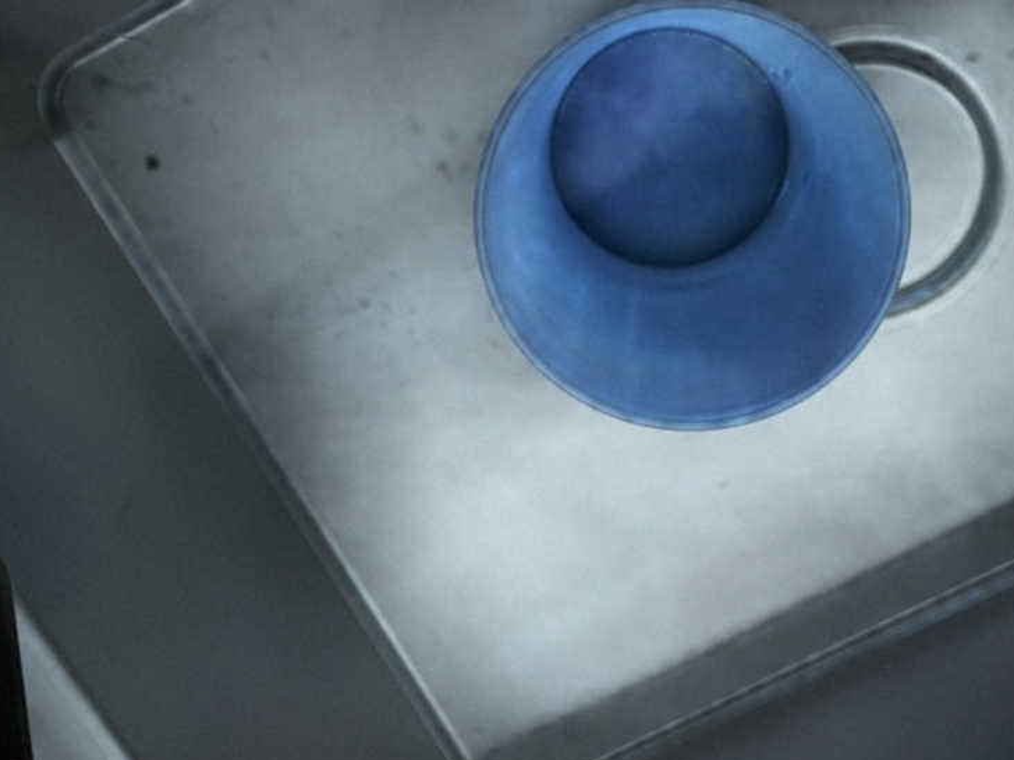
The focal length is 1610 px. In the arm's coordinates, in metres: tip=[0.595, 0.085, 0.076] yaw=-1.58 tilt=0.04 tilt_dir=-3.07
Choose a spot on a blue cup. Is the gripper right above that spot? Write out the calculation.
Blue cup: pixel (631, 226)
Going straight down, the gripper lands at: (660, 241)
Gap right in the image ≈ -0.004 m
Gap up in the image ≈ 0.003 m
Image right, in the arm's axes = (cos(yaw), sin(yaw)) = (cos(-1.58), sin(-1.58)) = (-0.009, -1.000)
Image up, in the arm's axes = (-sin(yaw), cos(yaw)) = (1.000, -0.009)
Move = gap right * image right + gap up * image up = -0.004 * (-0.009, -1.000) + 0.003 * (1.000, -0.009) = (0.003, 0.004) m
Goal = tip + move = (0.595, 0.085) + (0.003, 0.004) = (0.598, 0.089) m
Distance to move = sqrt(0.003^2 + 0.004^2) = 0.005 m
Lined up (within 0.02 m)? 0.005 < 0.02, so yes
